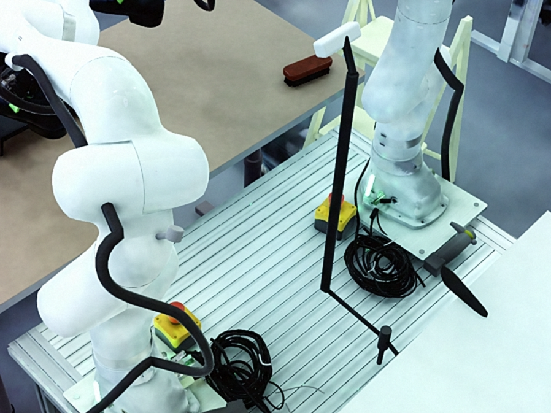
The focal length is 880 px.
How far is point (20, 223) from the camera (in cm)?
191.5
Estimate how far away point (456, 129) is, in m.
3.051
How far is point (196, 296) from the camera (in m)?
1.987
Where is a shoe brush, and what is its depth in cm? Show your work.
Pixel: (300, 75)
Edges: (284, 78), (332, 59)
Apparent span = √((332 − 284)² + (78 − 59)²) = 52 px
Physical span ≈ 13.6 cm
Distance = focal length × physical span / apparent span = 880 × 13.6 / 52 = 230.2 cm
